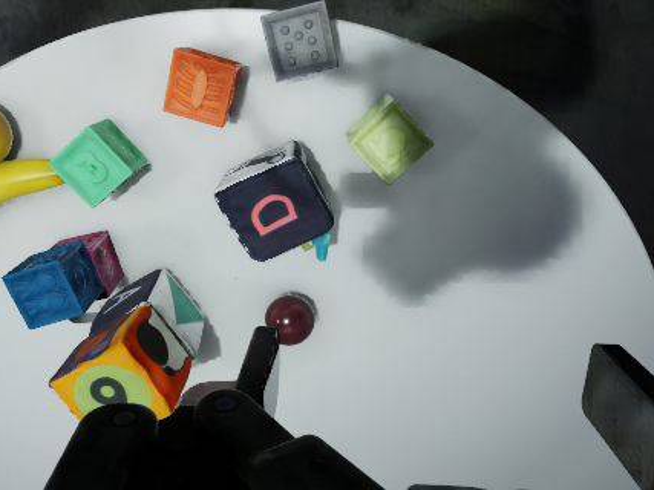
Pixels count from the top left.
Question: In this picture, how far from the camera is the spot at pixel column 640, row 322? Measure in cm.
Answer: The photo places the spot at pixel column 640, row 322 at a depth of 62.2 cm.

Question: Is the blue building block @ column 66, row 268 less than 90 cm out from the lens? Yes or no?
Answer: yes

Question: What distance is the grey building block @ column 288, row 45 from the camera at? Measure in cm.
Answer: From the lens, the grey building block @ column 288, row 45 is about 45.6 cm away.

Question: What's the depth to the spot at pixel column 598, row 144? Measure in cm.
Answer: The distance between the camera and the spot at pixel column 598, row 144 comes out to 129.5 cm.

